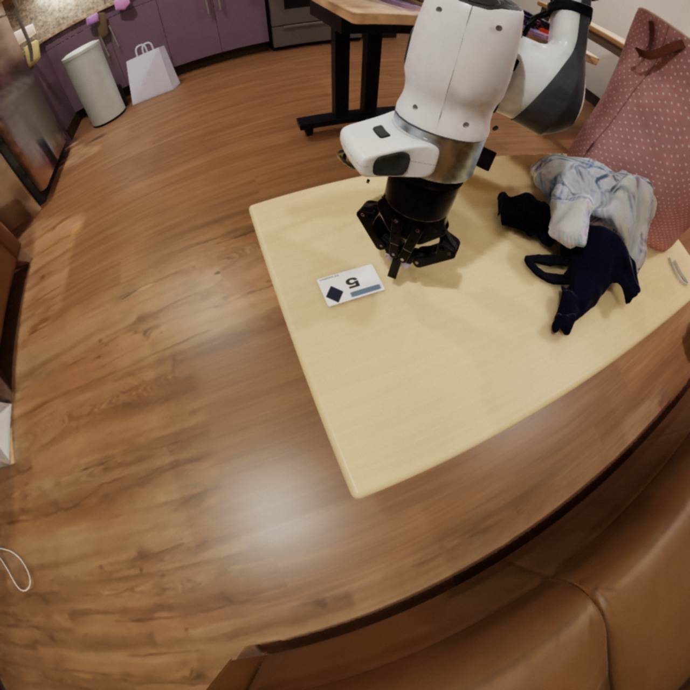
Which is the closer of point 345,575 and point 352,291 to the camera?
point 352,291

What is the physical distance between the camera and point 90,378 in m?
0.86

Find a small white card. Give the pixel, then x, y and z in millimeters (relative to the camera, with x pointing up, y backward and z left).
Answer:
(366, 285), at (84, -470, -31)

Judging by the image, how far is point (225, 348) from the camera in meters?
0.91

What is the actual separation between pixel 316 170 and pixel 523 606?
4.782 ft

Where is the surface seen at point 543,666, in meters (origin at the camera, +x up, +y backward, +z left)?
(-0.426, -0.241, -0.263)

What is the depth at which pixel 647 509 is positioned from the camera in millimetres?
378

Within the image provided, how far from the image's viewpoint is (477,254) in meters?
0.50

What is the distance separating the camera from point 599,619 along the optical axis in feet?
0.88

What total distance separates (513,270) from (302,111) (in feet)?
4.99

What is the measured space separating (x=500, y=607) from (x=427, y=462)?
355mm

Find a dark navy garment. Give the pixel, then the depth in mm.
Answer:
(593, 266), 430 mm

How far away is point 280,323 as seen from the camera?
94.5 centimetres

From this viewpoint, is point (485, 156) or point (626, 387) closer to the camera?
point (485, 156)

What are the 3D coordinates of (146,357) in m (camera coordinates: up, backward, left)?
(-0.037, -0.898, 0.599)

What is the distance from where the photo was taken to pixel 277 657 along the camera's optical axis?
48.8 centimetres

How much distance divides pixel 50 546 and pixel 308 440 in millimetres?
946

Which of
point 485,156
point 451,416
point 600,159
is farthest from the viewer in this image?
point 600,159

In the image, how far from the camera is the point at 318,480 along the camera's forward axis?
776mm
